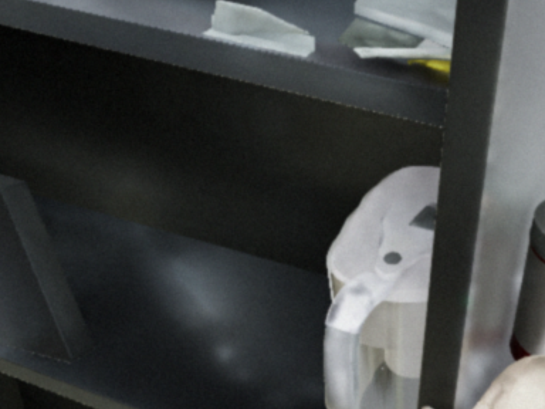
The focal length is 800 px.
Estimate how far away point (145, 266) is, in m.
1.019
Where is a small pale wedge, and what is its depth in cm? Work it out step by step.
Position in the image: (254, 29)
Endpoints: (257, 46), (265, 11)
Size in the image = sqrt((265 - 257)**2 + (46 - 11)**2) = 36 px
Physical size ~ 2.4 cm
Depth = focal length * physical size / size in the image = 800 * 2.4 / 36 = 53.3 cm
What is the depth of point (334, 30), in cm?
55.9
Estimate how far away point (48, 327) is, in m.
0.853
